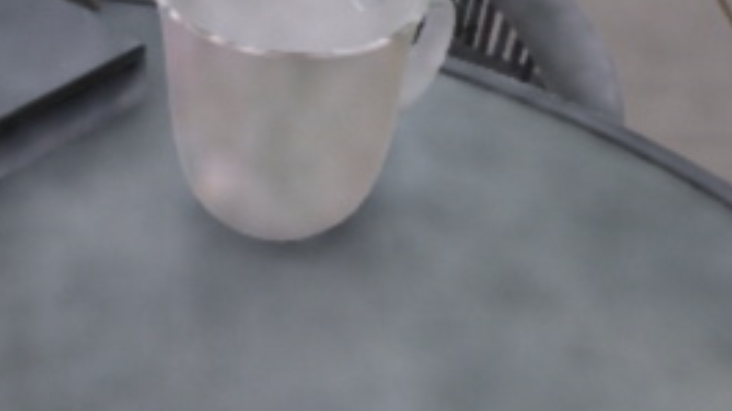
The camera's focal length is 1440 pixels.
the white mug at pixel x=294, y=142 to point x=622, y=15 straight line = 179 centimetres
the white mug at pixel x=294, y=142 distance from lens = 50 centimetres
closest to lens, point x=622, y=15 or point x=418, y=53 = point x=418, y=53
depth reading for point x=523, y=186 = 59 centimetres
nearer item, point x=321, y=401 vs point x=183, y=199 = point x=321, y=401
